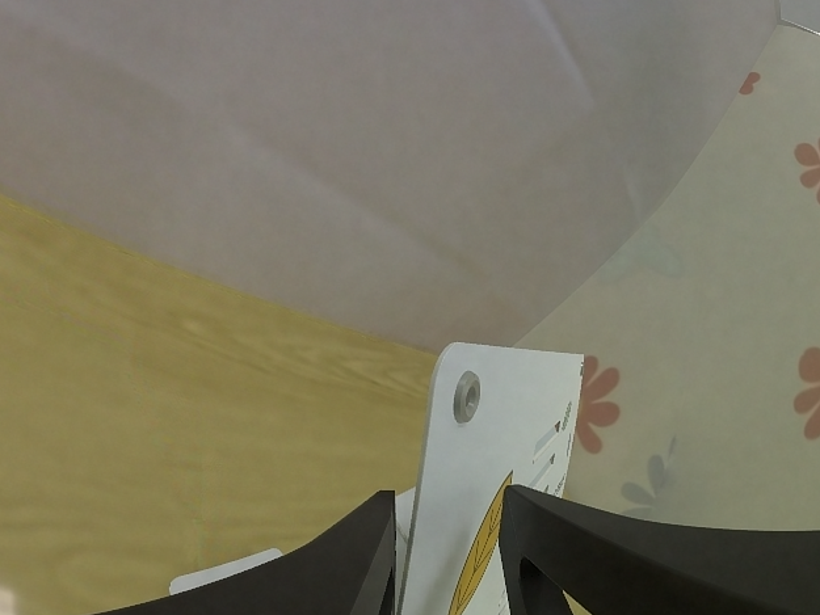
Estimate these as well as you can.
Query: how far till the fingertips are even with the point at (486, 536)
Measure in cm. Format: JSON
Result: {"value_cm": 1.4}
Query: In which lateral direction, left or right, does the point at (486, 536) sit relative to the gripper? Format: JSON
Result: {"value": "right"}
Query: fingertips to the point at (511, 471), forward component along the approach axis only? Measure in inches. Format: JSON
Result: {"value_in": 1.0}
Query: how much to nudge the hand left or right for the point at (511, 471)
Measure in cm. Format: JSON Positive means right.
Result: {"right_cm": 1.9}
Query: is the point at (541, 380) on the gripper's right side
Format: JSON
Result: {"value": true}
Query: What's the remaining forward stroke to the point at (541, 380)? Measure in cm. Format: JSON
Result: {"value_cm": 4.8}
